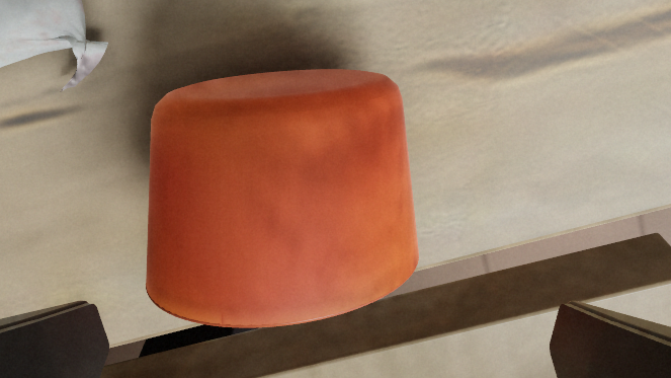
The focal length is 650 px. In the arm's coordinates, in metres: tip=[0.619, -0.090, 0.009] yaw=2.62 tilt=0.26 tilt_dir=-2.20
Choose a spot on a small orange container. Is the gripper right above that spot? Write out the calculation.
Small orange container: pixel (320, 166)
Where the gripper would land: (331, 213)
Gap right in the image ≈ -0.002 m
Gap up in the image ≈ 0.010 m
Image right, in the arm's axes = (cos(yaw), sin(yaw)) = (cos(2.62), sin(2.62)) = (-0.867, 0.498)
Image up, in the arm's axes = (-sin(yaw), cos(yaw)) = (-0.498, -0.867)
Move = gap right × image right + gap up × image up = -0.002 × (-0.867, 0.498) + 0.010 × (-0.498, -0.867) = (-0.003, -0.010) m
Target = tip + move = (0.619, -0.090) + (-0.003, -0.010) = (0.616, -0.100) m
Length of the move = √((-0.003)² + (-0.010)²) = 0.010 m
Lined up (within 0.02 m)? 0.010 < 0.02, so yes
